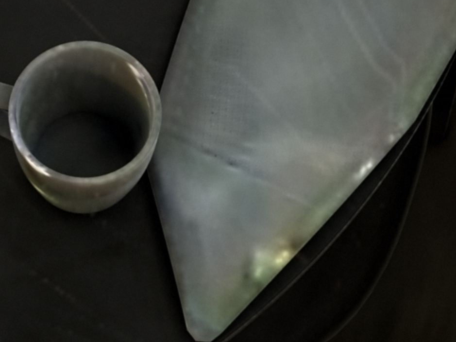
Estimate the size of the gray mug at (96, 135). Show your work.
True size ≈ 9.6 cm
Endpoints: (30, 62), (138, 181)
Size in the image = sqrt((138 - 30)^2 + (181 - 62)^2) = 161 px
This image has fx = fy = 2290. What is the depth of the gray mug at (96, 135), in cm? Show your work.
Distance = focal length * true size / size in the image = 2290 * 9.6 / 161 = 136.5 cm
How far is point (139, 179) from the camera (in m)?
1.46
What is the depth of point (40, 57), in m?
1.36
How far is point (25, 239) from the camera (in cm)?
144.2
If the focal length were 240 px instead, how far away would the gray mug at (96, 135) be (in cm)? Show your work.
Distance = focal length * true size / size in the image = 240 * 9.6 / 161 = 14.3 cm
